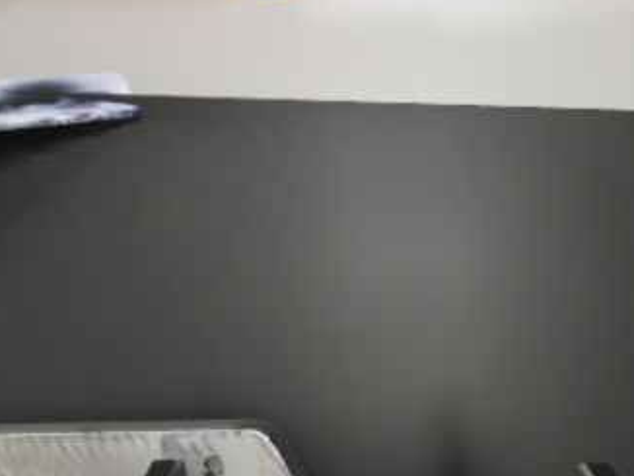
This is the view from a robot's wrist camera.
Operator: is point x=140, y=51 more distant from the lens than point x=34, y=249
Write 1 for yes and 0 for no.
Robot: 1
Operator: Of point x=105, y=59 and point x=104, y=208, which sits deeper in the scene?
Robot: Point x=105, y=59 is further away.
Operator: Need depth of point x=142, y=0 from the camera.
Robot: Looks like 9.5 in.
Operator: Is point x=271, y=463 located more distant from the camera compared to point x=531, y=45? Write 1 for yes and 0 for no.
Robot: 0
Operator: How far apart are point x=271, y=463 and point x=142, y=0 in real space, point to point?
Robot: 9.5 in or so.
